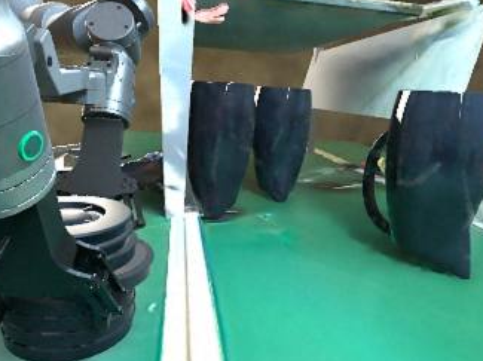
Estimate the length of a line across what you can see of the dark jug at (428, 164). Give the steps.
Physical size ≈ 21.5 cm
Edges: (410, 255), (444, 90)
Size in pixels = √((444 - 410)² + (255 - 90)²) = 168 px
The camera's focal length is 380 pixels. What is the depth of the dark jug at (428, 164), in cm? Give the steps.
Distance = focal length · physical size / size in pixels = 380 · 21.5 / 168 = 48.6 cm
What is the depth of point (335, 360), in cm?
32.0
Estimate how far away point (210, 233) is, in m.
0.588
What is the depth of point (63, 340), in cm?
29.5
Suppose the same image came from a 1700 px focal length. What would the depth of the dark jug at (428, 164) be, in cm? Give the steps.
Distance = focal length · physical size / size in pixels = 1700 · 21.5 / 168 = 217.6 cm
